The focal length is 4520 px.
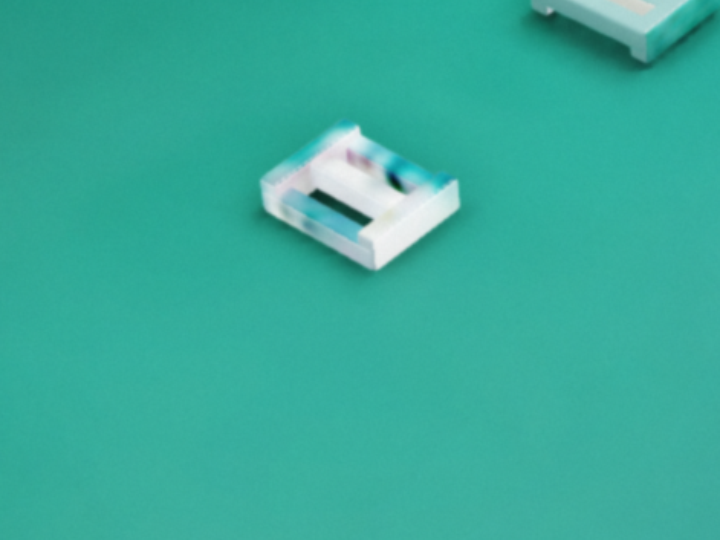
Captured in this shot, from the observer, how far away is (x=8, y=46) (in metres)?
0.597

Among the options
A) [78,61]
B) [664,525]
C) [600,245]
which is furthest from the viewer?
[78,61]

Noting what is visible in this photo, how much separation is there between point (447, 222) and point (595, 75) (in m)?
0.034

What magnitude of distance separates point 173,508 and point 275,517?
0.012 m

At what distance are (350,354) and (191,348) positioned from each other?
20 mm

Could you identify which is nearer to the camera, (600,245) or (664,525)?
(664,525)

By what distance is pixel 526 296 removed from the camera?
55.1cm

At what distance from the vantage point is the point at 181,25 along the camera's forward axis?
1.959 feet

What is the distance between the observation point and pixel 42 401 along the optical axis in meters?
0.544

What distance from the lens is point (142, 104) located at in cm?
58.5

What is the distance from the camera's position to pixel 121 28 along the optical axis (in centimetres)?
59.8

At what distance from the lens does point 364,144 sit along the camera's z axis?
1.870 feet

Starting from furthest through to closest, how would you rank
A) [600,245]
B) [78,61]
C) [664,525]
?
[78,61] > [600,245] > [664,525]

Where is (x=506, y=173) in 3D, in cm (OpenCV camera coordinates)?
(1.8, -1.2, 56.9)

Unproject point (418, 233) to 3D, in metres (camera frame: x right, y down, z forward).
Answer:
(0.007, -0.005, 0.560)

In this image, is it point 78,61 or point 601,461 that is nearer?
point 601,461

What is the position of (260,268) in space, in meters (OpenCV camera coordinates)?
(-0.012, 0.000, 0.559)

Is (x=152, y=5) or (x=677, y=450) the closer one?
(x=677, y=450)

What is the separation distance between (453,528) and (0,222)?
0.082 m

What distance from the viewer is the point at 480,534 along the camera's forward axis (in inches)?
20.48

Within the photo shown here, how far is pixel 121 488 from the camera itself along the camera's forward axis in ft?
1.742

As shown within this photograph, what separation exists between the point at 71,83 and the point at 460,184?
57 mm

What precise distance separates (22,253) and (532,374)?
69 millimetres
